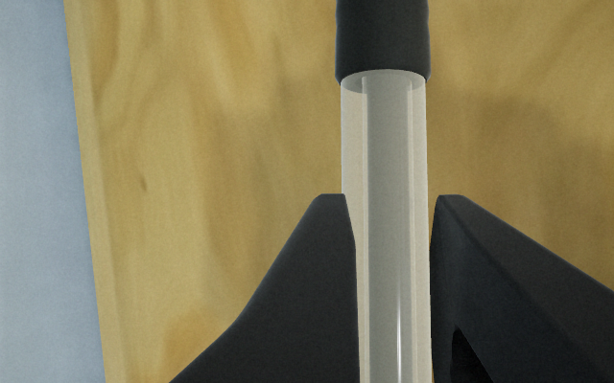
Find the depth of the spot at (x=439, y=159).
a: 69.3 cm
b: 36.8 cm
c: 19.5 cm
d: 10.4 cm

c: 19.5 cm

Kindly provide the distance between the spot at (x=441, y=227) and the spot at (x=459, y=149).
a: 12.3 cm
b: 6.7 cm

a: 12.3 cm

Need depth of the spot at (x=51, y=294) from the camera.
a: 13.6 cm
b: 7.3 cm
c: 25.5 cm

c: 25.5 cm

Which one is less deep in the scene, the spot at (x=441, y=227) or the spot at (x=459, y=149)?
a: the spot at (x=441, y=227)
b: the spot at (x=459, y=149)

a: the spot at (x=441, y=227)

Say the depth of the spot at (x=540, y=48).
a: 18.4 cm
b: 30.8 cm

a: 18.4 cm

What's the distance to the spot at (x=437, y=322) from the camera position?
a: 7.5 cm
b: 12.3 cm

a: 7.5 cm

Length of the straight line joining the spot at (x=437, y=322) and the spot at (x=165, y=15)?
a: 22.3 cm
b: 14.1 cm

a: 22.3 cm

